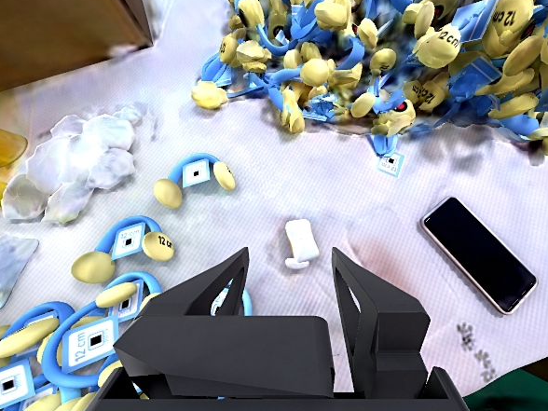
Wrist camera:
(1) what's the in-plane offset to the white crumpled scraps at (79, 163) from the tool tip's line
Solution: Left: 13.0 inches, up: 1.0 inches.
(2) Horizontal and vertical move so the jaws point at the black smartphone at (514, 277)?
Solution: Right: 12.2 inches, down: 4.6 inches.
(3) What's the left-right separation from the fingertips to the headphones at (157, 246)?
Solution: Left: 7.0 inches.
(4) Please give the horizontal and the vertical move that line up the jaws with the spot at pixel (501, 310).
Solution: Right: 10.9 inches, down: 5.8 inches.
(5) Does the spot at pixel (73, 165) lie closer than 7 inches to the tips of the claw? (Y/N)
Solution: N.
(6) how far to the spot at pixel (69, 198) from the fingertips
Solution: 14.8 inches.
